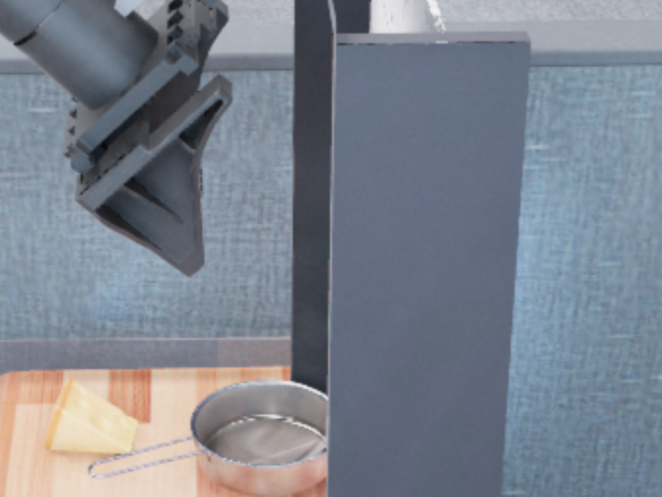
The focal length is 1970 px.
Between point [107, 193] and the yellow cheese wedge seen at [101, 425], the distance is 0.32 m.
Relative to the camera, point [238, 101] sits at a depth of 1.37 m.
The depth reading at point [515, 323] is 1.47 m.
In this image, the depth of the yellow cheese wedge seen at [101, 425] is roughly 1.31 m.
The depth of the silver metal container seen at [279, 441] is 1.32 m.
